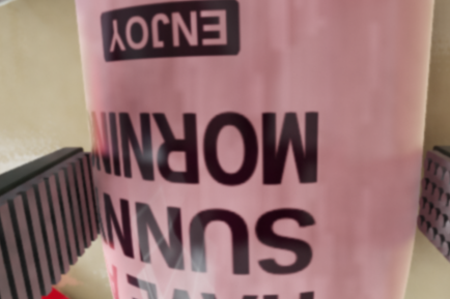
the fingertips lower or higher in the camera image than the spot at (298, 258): higher
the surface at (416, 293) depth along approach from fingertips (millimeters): 14
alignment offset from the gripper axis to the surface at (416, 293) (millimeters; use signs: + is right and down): 57, 48
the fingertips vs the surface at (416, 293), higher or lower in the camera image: higher
